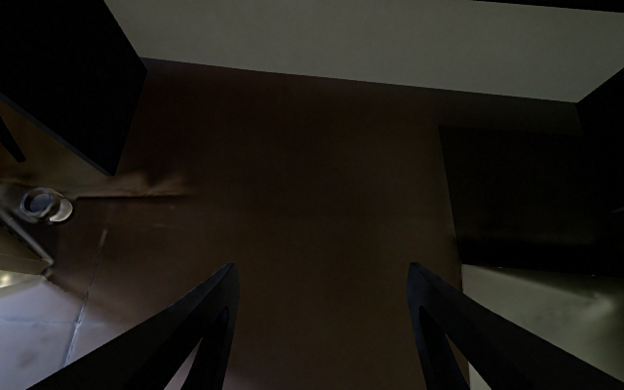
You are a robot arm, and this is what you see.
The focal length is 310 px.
(1) Any idea how far the spot at pixel (139,350) is from the spot at pixel (622,184) in inches?
Solution: 56.3 inches
(2) The spot at pixel (599,149) vs the spot at pixel (86,46): is the first one farther from the camera? Write 1 for yes and 0 for no.
Solution: 1
(3) I wonder if the spot at pixel (622,184) is further away from the camera than the spot at pixel (139,350). Write 1 for yes and 0 for no.
Solution: 1
(4) The spot at pixel (602,114) nearer to the lens than the spot at pixel (448,329)? Write 1 for yes and 0 for no.
Solution: 0
(5) how far away is the spot at pixel (46,68) from the camera in this shot
Answer in inches.
Solution: 29.8 inches
